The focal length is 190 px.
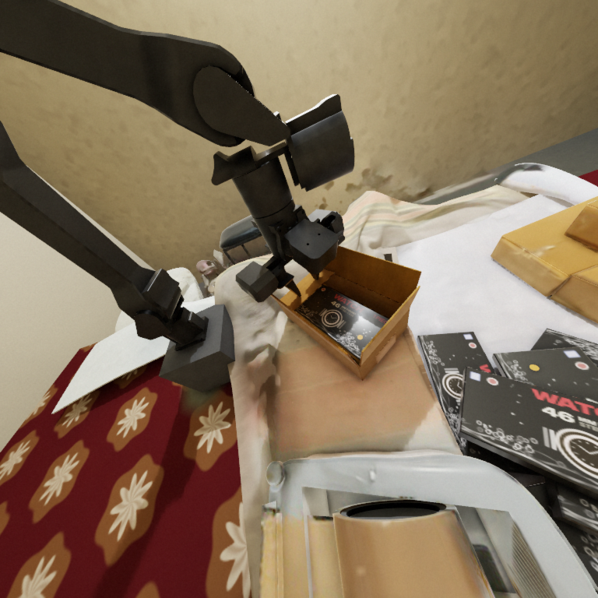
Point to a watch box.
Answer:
(522, 428)

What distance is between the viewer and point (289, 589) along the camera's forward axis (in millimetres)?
124

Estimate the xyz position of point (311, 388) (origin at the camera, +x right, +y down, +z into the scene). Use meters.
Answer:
(0.020, 0.140, 0.291)

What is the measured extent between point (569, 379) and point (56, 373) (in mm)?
1722

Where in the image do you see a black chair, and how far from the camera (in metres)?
[236, 237], 1.107 metres

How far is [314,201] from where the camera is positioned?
1.391 meters

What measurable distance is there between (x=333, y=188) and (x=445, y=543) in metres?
1.559

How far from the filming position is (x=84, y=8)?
755 millimetres

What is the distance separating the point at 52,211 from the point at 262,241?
4.684 feet

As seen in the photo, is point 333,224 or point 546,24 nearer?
point 333,224

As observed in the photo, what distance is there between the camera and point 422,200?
142.1 cm

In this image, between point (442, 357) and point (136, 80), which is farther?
point (442, 357)

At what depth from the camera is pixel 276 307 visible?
427 mm

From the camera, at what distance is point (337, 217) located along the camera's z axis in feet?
0.730

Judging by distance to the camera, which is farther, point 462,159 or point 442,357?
point 462,159

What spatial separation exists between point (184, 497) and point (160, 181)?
1.567 m

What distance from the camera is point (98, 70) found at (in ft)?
0.451

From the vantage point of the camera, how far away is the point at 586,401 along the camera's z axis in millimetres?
189

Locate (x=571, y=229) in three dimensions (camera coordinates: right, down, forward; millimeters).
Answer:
(452, -116, 309)

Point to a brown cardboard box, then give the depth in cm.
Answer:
[353, 269], 30.9 cm
